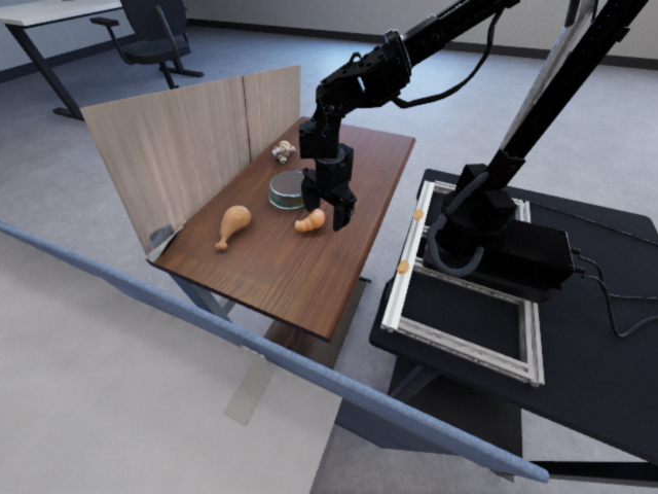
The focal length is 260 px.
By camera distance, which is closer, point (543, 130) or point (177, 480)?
point (177, 480)

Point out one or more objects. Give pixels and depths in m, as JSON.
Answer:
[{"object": "brown toy chicken drumstick", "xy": [238, 213], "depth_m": 0.460}, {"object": "croissant", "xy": [317, 214], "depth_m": 0.472}]

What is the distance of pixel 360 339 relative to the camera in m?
1.066

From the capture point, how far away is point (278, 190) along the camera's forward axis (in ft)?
1.672

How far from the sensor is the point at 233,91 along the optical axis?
511 millimetres

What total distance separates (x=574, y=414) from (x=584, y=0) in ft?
1.822

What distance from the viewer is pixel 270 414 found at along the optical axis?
28.4 centimetres

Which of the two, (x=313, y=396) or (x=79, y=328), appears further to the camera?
(x=79, y=328)

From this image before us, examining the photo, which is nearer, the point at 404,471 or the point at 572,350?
the point at 572,350

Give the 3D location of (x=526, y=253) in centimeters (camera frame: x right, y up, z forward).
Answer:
(29.7, -1.0, 39.2)

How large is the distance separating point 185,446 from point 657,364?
64.8 cm

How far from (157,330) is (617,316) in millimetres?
718

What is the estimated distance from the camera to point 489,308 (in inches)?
17.58

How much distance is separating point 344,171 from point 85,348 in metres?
0.410

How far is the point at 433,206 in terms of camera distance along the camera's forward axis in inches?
24.09

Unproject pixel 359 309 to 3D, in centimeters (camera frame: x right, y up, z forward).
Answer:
(13.2, -27.6, 115.0)

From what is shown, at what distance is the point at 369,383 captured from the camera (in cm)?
96.1

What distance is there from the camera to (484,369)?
38.4 cm
